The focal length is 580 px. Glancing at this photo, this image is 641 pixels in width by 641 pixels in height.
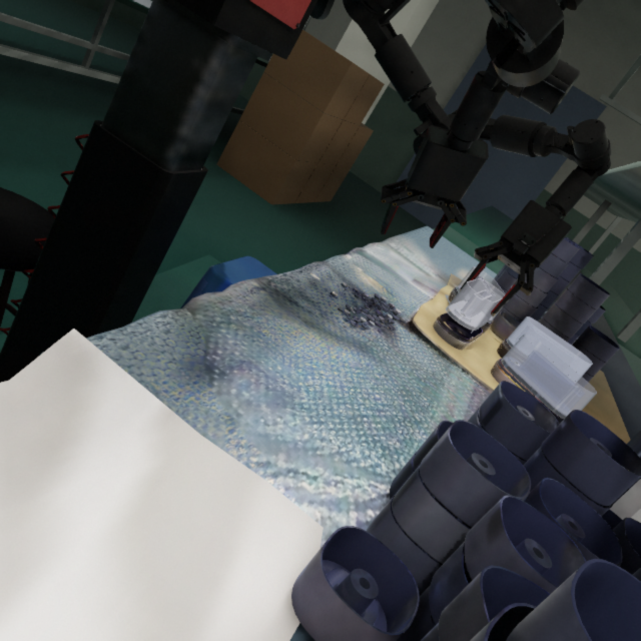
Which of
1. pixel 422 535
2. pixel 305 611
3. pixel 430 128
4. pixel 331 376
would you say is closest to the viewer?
pixel 305 611

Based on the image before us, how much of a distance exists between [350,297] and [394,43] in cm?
60.1

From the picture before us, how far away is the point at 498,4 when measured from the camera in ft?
1.468

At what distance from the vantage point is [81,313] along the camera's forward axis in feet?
3.414

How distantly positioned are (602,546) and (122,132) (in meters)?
0.870

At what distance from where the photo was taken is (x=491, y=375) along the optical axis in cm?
108.8

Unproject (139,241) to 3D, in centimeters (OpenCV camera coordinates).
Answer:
(-30.9, -13.4, 98.5)

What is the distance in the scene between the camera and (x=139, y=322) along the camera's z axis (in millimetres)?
610

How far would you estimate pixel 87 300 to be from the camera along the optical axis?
1029mm

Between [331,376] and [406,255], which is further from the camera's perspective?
[406,255]

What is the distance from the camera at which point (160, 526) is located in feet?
1.350

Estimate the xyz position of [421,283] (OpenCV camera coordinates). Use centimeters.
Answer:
(24.6, -8.9, 141.3)

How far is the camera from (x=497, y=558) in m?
0.394

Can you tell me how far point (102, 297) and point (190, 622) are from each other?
759 millimetres

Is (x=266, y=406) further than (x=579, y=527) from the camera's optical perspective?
Yes

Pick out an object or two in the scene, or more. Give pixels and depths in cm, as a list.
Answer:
- dark container (361, 572): 43.2 cm
- translucent tank (570, 394): 99.2 cm

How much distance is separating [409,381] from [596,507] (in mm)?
373

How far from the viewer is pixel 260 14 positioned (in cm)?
86.3
